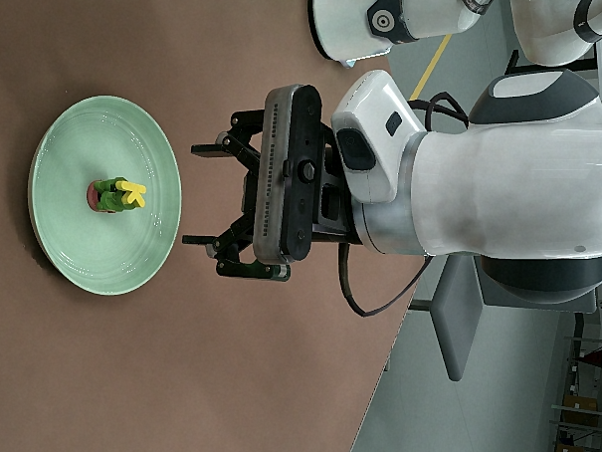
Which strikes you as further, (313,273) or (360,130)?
(313,273)

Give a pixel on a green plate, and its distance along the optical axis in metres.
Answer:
(80, 234), 0.647 metres

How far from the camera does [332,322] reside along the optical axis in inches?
44.82

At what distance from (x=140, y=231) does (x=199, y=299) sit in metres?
0.139

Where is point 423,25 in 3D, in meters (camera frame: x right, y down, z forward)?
(0.181, -0.298, 0.992)

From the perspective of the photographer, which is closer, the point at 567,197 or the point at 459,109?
the point at 567,197

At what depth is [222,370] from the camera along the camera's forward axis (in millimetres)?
864

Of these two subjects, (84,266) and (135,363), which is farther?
(135,363)

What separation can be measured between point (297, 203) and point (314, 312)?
0.667 m

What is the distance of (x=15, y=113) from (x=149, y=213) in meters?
0.191

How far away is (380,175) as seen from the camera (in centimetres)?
44.2

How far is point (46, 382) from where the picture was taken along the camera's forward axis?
62.0 cm

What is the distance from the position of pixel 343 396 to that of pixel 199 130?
59.2 cm

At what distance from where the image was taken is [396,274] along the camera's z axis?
4.557 ft

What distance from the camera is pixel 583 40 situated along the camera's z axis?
0.916 m

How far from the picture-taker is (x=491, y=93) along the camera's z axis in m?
0.475

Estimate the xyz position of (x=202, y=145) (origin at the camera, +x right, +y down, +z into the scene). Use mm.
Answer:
(-87, -71, 583)

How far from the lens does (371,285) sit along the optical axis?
1.279 m
